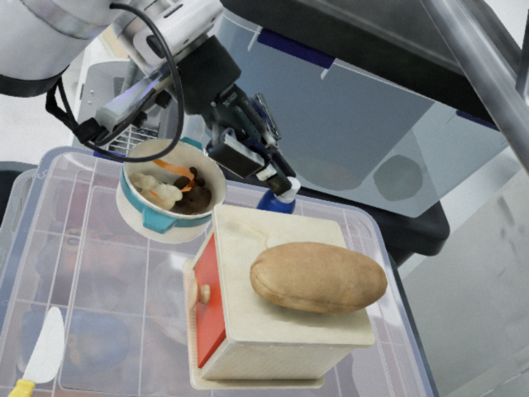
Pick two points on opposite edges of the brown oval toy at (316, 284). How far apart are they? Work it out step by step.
Physical size ≈ 6.1 cm
Opposite edges: (313, 311), (323, 243)
Apparent size = √((323 − 313)² + (311 − 243)²) = 69 px
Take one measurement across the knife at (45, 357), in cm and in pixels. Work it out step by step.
Physical size ≈ 2.6 cm
Opposite edges: (33, 352), (60, 365)
Apparent size = √((60 − 33)² + (365 − 352)²) = 30 px
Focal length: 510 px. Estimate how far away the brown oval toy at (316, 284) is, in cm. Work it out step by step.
Depth = focal length × physical size ÷ apparent size = 510 × 6.1 ÷ 69 = 45.1 cm
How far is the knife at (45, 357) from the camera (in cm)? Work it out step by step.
Depth = focal length × physical size ÷ apparent size = 510 × 2.6 ÷ 30 = 44.2 cm
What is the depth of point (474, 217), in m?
1.568
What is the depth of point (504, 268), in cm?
142.7
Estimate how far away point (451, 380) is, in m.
1.528
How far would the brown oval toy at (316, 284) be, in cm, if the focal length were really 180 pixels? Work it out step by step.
Depth = focal length × physical size ÷ apparent size = 180 × 6.1 ÷ 69 = 15.9 cm
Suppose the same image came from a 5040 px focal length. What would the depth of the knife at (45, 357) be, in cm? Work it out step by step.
Depth = focal length × physical size ÷ apparent size = 5040 × 2.6 ÷ 30 = 436.8 cm
